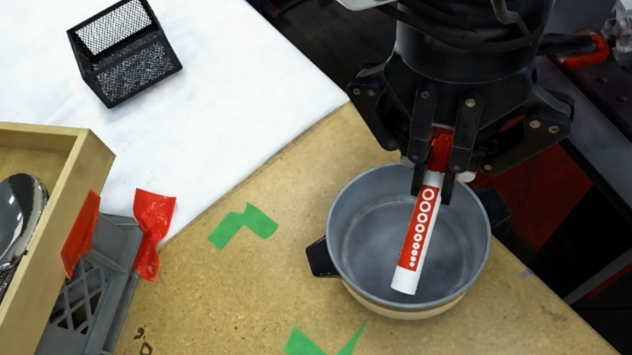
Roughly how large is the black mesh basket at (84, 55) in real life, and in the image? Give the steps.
Physical size ≈ 11.6 cm
Opposite edges: (99, 12), (143, 90)
Size in pixels = √((143 - 99)² + (90 - 12)²) = 90 px
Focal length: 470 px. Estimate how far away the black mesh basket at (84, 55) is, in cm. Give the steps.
Distance = focal length × physical size / size in pixels = 470 × 11.6 / 90 = 60.6 cm
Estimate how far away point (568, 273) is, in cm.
65.8
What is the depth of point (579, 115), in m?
0.427
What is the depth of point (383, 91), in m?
0.309
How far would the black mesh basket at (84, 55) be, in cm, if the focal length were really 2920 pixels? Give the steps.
Distance = focal length × physical size / size in pixels = 2920 × 11.6 / 90 = 376.4 cm
